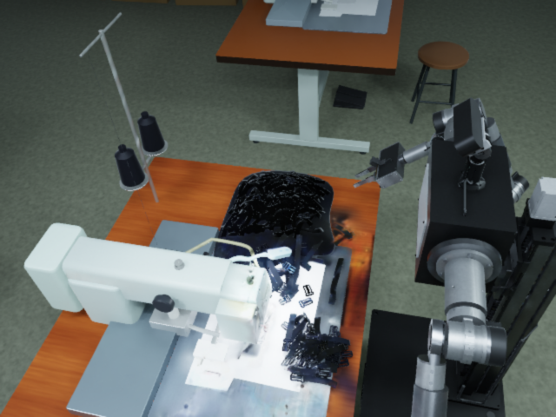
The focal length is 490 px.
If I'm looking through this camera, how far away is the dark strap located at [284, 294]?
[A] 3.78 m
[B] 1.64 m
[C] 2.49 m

[B]

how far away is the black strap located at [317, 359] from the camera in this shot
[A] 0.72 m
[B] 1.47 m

[B]

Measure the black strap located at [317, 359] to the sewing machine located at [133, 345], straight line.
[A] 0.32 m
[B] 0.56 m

[B]

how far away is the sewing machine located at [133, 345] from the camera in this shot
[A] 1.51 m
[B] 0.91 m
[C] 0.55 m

[A]

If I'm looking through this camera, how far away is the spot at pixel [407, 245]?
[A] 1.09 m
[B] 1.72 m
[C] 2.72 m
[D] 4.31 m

[C]

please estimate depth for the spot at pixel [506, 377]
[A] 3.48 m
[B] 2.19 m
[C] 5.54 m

[B]

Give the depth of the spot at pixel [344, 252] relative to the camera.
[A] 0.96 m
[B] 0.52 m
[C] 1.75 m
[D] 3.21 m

[C]

